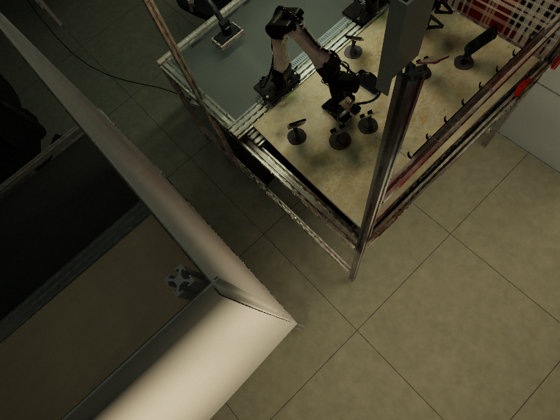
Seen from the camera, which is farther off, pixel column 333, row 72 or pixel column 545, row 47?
pixel column 545, row 47
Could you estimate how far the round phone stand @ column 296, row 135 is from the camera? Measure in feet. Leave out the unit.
5.1
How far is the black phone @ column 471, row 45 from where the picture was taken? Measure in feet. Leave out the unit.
5.0
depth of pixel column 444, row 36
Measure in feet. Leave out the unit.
5.5
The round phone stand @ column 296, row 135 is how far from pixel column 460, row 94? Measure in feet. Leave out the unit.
2.4
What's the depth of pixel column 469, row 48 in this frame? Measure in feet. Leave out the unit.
5.0
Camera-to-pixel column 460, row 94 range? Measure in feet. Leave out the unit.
5.1
